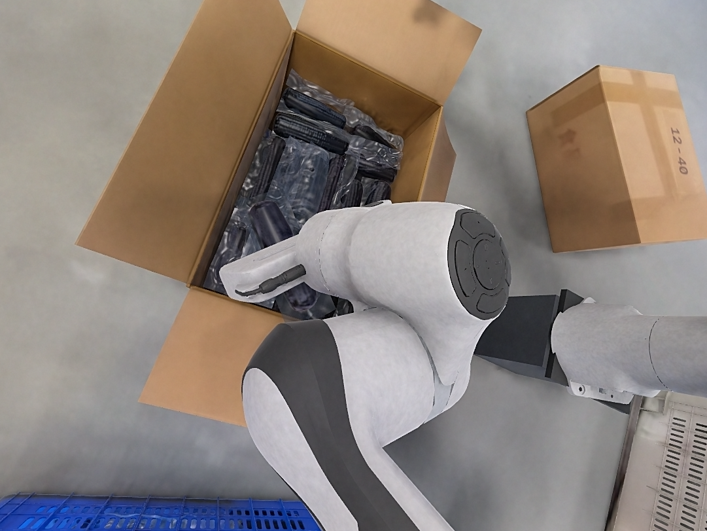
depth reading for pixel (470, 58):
35.9 in
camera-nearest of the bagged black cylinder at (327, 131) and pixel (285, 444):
pixel (285, 444)
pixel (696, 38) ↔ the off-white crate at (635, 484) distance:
67.7 in
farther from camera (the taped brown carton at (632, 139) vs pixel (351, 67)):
the taped brown carton at (632, 139)
